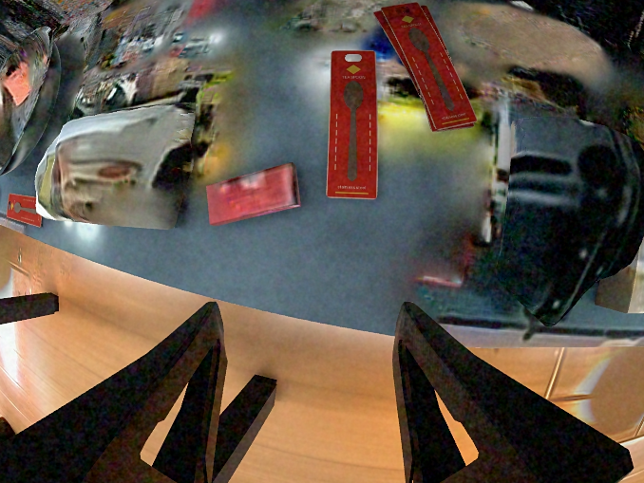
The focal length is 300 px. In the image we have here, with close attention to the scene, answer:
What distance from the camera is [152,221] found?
0.821ft

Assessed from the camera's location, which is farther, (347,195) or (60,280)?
(60,280)

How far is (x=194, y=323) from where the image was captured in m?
0.077

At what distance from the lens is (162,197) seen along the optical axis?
0.824 ft

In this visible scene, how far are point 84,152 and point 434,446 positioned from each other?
0.352m

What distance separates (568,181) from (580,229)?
0.033 metres

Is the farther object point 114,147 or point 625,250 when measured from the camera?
point 114,147

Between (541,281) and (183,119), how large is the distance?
343 millimetres

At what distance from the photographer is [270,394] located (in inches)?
15.80

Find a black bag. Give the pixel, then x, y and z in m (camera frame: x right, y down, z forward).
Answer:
[589,207], at (0.169, -0.020, 0.139)

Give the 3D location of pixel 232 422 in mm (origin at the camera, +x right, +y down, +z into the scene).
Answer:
(-105, 221, 311)

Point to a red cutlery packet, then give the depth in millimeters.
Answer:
[25, 205], 318 millimeters

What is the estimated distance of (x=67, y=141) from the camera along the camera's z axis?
0.756 feet

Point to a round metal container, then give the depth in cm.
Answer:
(12, 127), 32.5 cm

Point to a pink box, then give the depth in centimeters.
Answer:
(266,183), 24.5 centimeters

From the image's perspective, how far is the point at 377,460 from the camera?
1.411ft

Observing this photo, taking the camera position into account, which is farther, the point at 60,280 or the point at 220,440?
the point at 60,280

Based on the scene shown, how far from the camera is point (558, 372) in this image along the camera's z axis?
39.0 centimetres

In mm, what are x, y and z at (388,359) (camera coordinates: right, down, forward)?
(101, 178, 430)

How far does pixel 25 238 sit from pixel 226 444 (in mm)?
785

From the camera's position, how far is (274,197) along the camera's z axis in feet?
0.802
